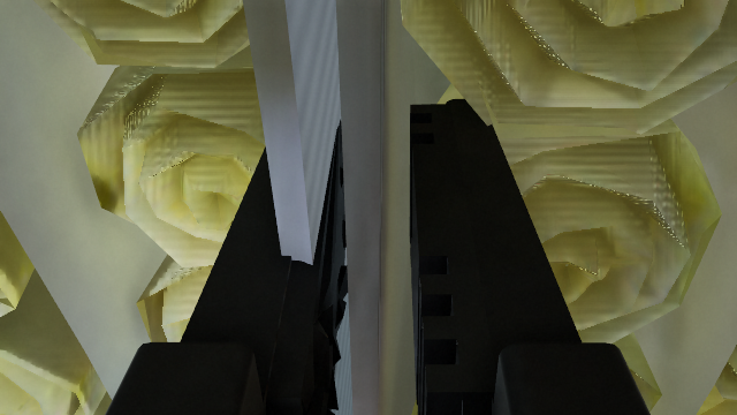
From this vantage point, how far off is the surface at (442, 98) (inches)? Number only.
3.5
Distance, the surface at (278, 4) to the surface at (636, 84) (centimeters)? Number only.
3.4
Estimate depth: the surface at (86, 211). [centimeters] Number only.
9.3
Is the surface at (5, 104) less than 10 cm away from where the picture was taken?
yep
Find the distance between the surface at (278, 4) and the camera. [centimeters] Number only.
3.4
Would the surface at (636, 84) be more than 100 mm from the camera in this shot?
nope
